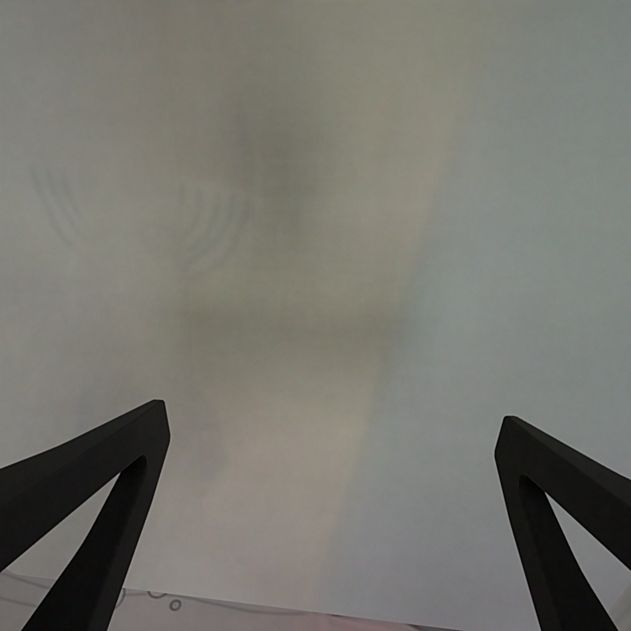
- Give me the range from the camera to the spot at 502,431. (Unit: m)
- Approximately 0.111 m
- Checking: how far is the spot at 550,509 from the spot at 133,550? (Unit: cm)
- Approximately 9.7 cm
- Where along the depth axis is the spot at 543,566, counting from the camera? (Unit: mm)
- Approximately 90 mm
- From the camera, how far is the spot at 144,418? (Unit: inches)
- Approximately 4.0 in
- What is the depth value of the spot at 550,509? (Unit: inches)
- Approximately 3.8 in
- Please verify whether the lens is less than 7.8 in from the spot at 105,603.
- Yes
